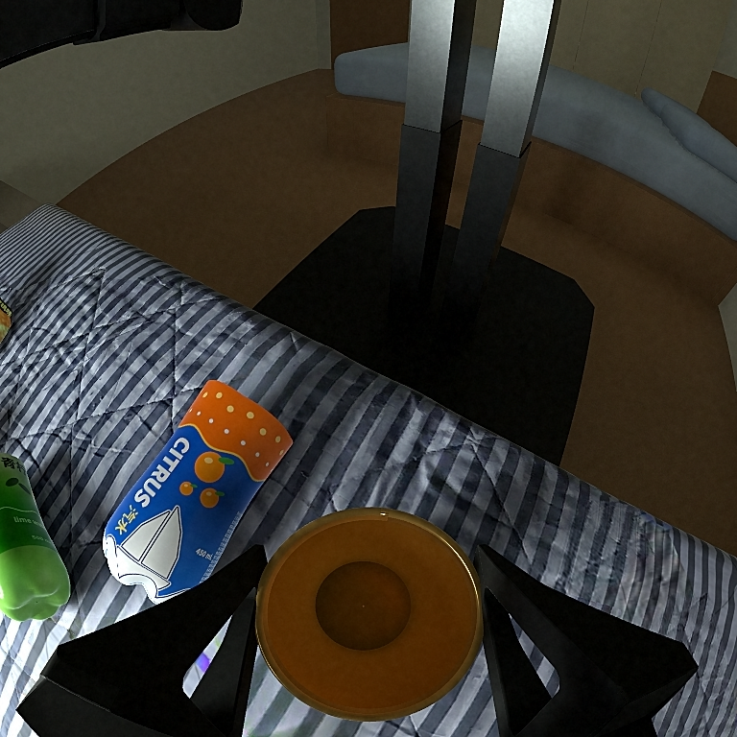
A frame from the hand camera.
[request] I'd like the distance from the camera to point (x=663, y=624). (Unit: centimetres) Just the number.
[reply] 15.6
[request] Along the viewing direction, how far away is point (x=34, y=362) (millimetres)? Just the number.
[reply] 272
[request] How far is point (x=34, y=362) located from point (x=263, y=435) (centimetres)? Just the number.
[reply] 31.4
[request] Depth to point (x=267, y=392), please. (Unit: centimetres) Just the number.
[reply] 26.2
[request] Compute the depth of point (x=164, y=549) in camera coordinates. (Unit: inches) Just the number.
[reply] 5.6
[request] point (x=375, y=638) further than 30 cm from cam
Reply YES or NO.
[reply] NO
